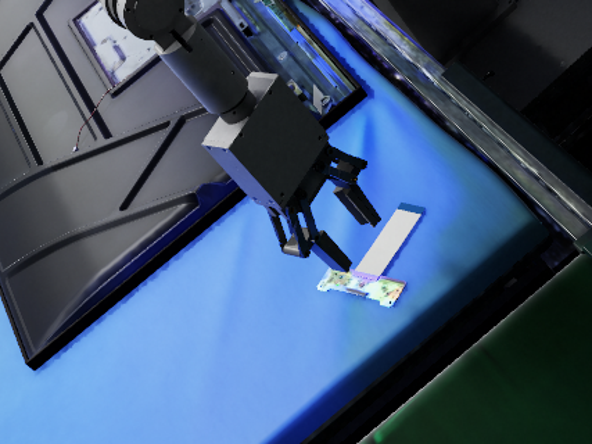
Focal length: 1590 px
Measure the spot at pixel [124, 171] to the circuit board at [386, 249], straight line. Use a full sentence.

As the crow flies, the spot at pixel [124, 171] to the circuit board at [386, 249] is 1.5 ft.

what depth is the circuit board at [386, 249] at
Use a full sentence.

The circuit board at [386, 249] is at a depth of 5.6 ft.

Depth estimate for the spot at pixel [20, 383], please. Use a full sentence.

From the viewpoint of this photo, the spot at pixel [20, 383] is 6.3 ft away.

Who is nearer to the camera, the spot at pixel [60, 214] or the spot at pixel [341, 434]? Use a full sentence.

Of the spot at pixel [60, 214] and the spot at pixel [341, 434], the shallower in depth is the spot at pixel [341, 434].

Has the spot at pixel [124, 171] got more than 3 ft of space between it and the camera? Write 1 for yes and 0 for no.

1

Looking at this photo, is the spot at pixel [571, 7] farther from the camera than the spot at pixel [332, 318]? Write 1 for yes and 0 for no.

1

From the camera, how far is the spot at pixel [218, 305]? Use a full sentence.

The range from the camera to the spot at pixel [218, 305] is 5.9 ft.

